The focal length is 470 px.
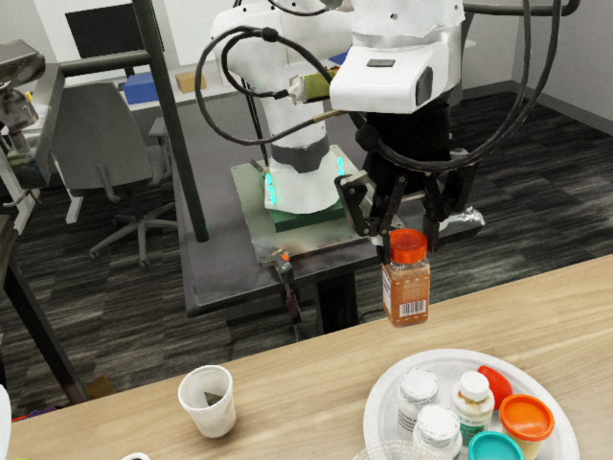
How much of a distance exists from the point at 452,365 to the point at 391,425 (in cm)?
11.0

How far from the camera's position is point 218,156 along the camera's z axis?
1.35m

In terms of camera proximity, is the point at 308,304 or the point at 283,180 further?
the point at 308,304

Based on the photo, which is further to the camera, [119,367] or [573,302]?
[119,367]

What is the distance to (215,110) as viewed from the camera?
1.69 metres

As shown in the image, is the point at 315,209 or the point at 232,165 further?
the point at 232,165

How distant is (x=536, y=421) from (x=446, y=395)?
0.366ft

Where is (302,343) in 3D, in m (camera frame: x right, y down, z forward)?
(-0.006, 0.160, 0.658)

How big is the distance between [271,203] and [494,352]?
0.54 meters

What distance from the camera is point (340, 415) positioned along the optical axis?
1.828ft

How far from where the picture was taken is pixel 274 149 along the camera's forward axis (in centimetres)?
91.0

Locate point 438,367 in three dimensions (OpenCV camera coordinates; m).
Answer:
(0.164, 0.171, 0.582)

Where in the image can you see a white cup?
(210, 377)

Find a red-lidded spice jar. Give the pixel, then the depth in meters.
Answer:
(402,293), 0.495 meters

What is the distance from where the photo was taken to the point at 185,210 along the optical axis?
1.11m

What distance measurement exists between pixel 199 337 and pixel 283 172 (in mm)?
1457

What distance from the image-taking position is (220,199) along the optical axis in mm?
1135

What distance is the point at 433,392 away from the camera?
1.546 feet

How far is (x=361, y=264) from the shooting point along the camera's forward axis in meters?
0.89
